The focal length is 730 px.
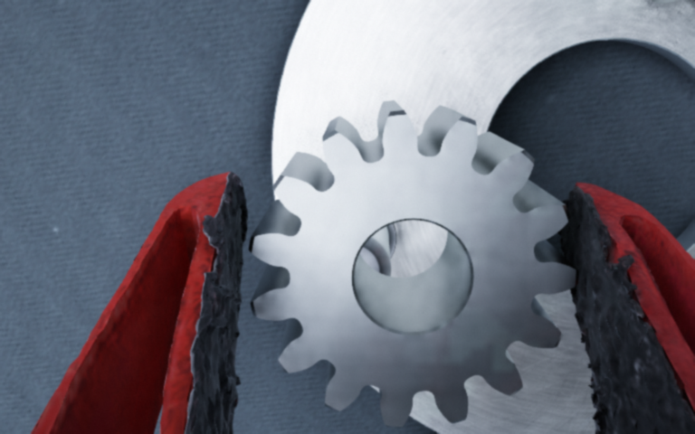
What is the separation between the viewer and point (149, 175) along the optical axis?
161 millimetres

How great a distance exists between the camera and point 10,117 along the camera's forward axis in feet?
0.524

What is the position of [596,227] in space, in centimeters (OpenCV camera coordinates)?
(2.9, 0.1, 8.6)

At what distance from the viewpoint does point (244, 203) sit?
9.8 cm

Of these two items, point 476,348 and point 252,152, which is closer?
point 476,348

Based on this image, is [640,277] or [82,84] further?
[82,84]

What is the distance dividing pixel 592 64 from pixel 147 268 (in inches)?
4.32

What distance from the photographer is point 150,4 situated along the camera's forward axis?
0.504 feet

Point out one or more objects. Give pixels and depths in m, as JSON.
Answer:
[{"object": "silver gear", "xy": [492, 208], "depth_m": 0.091}]

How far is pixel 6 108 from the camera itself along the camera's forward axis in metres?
0.159

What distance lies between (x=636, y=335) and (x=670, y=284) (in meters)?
0.015

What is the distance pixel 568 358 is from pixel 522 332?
7.1 cm

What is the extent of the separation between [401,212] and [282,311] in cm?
2.0

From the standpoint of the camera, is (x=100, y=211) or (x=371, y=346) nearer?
(x=371, y=346)

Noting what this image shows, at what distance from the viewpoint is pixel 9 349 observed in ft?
0.562

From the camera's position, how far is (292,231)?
0.311 ft

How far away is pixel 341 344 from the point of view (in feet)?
0.312

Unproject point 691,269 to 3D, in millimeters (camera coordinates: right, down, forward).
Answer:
(38, 6, 80)
